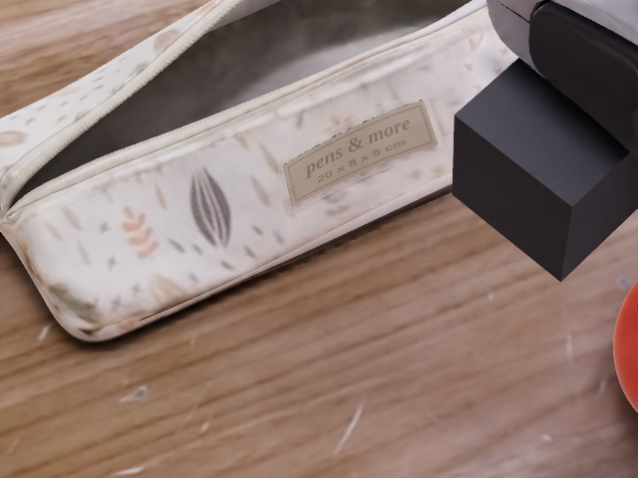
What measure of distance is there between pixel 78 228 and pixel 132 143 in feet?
0.175

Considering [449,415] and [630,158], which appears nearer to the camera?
[630,158]

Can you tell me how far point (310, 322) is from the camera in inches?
19.68

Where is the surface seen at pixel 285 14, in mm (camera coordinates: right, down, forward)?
(-11, -75, 556)

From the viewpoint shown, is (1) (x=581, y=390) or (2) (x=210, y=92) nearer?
(1) (x=581, y=390)

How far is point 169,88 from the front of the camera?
54.4 centimetres

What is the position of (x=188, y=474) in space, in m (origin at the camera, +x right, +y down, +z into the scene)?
(-0.037, 0.067, 0.478)

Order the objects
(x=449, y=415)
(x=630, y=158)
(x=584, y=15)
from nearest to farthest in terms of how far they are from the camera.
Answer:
1. (x=584, y=15)
2. (x=630, y=158)
3. (x=449, y=415)

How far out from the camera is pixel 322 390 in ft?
1.603

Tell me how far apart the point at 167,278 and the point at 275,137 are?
52 mm

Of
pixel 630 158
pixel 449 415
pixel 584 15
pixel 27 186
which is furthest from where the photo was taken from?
pixel 27 186

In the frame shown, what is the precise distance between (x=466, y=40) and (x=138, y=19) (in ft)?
0.394

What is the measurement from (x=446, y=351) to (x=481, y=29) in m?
0.098

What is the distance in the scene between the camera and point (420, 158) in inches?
20.02

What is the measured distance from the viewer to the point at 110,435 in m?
0.485

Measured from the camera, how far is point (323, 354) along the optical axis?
494 mm

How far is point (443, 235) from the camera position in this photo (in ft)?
1.681

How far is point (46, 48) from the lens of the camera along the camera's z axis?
0.556 meters

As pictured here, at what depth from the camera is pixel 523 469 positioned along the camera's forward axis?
473 millimetres

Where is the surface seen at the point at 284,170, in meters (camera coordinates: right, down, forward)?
(-0.010, -0.020, 0.494)

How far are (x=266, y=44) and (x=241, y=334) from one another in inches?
4.17
